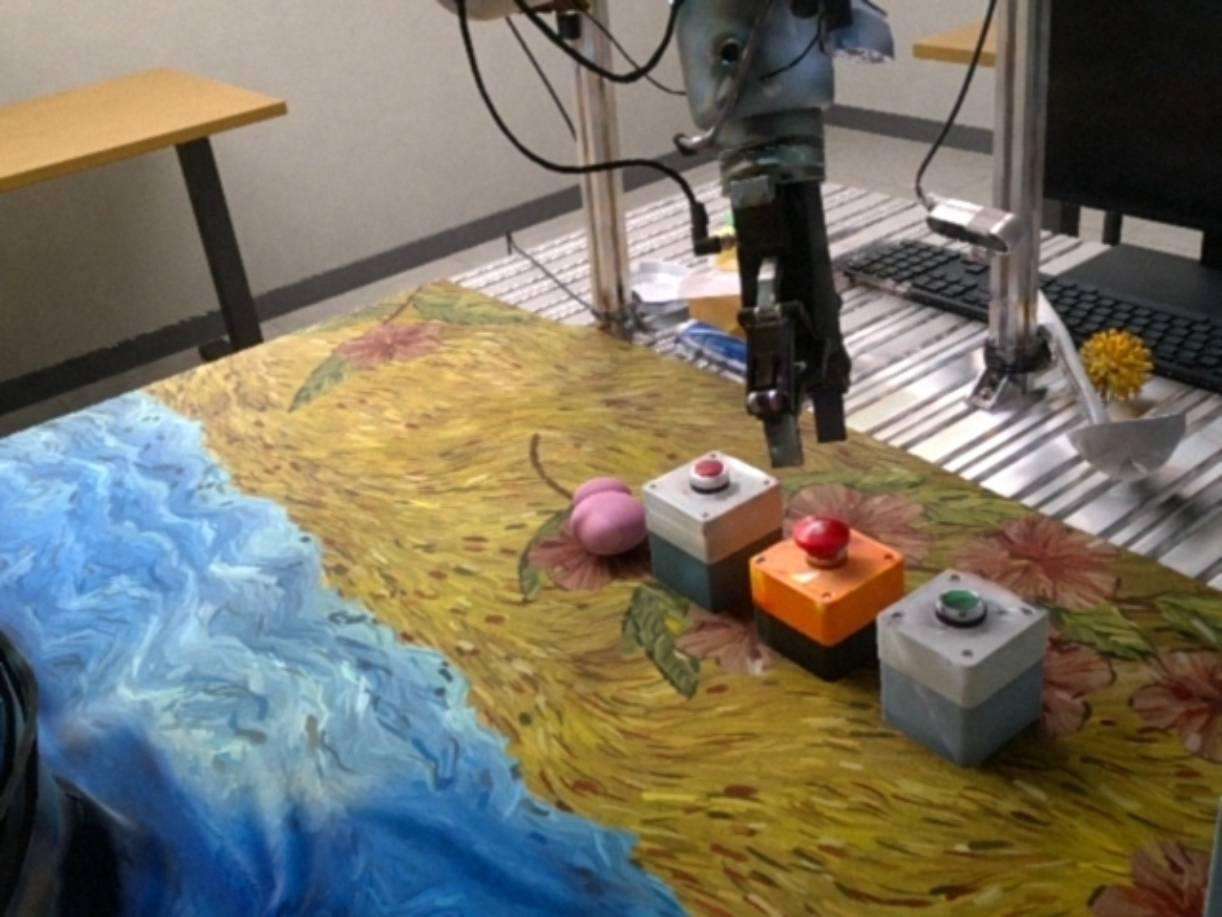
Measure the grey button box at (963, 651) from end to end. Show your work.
Real span ≈ 12.1 cm
Endpoints: (963, 569), (963, 767)
Span in pixels = 767 - 569 = 198 px
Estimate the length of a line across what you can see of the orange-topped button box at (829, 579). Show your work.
Real span ≈ 9.8 cm
Endpoints: (786, 656), (857, 531)
Span in pixels = sqrt((857 - 786)^2 + (656 - 531)^2) = 144 px
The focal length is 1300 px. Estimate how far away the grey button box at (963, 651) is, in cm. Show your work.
Distance from the camera = focal length * real span / span in pixels = 1300 * 12.1 / 198 = 79.4 cm
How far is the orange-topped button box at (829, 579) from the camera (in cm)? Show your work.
Distance from the camera = focal length * real span / span in pixels = 1300 * 9.8 / 144 = 88.5 cm
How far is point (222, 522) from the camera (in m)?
1.141
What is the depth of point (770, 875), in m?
0.721
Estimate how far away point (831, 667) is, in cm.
85.1
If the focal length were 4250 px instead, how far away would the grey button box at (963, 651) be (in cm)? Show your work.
Distance from the camera = focal length * real span / span in pixels = 4250 * 12.1 / 198 = 259.7 cm
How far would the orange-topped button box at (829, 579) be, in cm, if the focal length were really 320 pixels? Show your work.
Distance from the camera = focal length * real span / span in pixels = 320 * 9.8 / 144 = 21.8 cm
